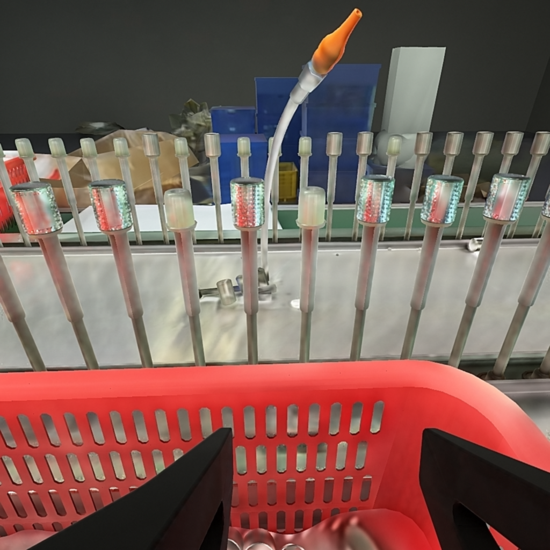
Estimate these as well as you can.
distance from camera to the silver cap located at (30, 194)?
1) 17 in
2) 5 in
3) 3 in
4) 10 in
4
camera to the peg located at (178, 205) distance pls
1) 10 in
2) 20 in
1
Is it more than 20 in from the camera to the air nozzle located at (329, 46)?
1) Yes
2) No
2
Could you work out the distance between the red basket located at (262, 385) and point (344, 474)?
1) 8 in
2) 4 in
2
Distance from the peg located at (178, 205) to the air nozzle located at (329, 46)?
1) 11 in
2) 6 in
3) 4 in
2
